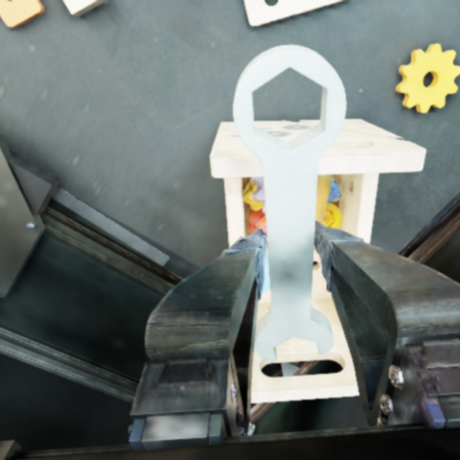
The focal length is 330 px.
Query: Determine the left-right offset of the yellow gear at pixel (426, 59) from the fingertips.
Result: Centering the tool tip on the yellow gear at pixel (426, 59) calls for a sideways translation of 13.1 centimeters to the right.
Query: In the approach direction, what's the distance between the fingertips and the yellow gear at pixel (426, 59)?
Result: Measured along the approach axis, the fingertips are short of the yellow gear at pixel (426, 59) by 18.5 centimeters.
